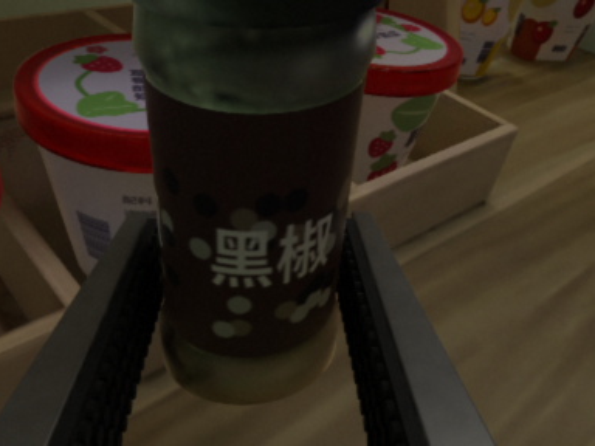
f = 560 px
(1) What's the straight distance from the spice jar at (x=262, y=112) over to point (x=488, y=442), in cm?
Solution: They're about 5.2 cm apart.
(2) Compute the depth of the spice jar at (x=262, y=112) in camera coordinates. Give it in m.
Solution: Maybe 0.077 m.
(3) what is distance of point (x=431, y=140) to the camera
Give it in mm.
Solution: Roughly 371 mm.
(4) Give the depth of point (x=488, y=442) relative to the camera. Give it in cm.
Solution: I'd say 7.2 cm.
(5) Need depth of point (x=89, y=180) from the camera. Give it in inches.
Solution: That's 7.8 in.
